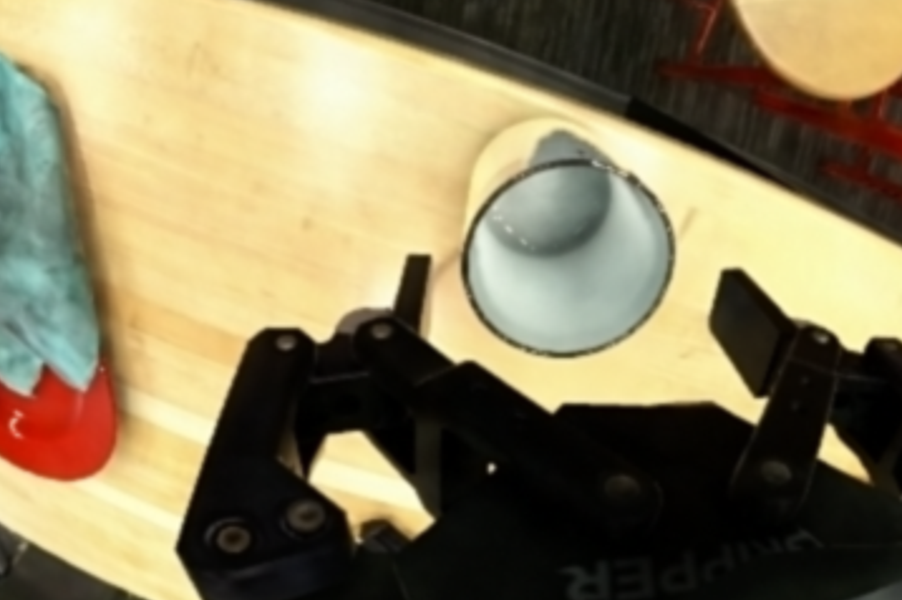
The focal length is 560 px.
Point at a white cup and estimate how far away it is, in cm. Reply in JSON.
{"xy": [570, 235], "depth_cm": 27.2}
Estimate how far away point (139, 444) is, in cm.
33.1
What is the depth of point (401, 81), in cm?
25.3
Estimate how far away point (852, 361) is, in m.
0.11
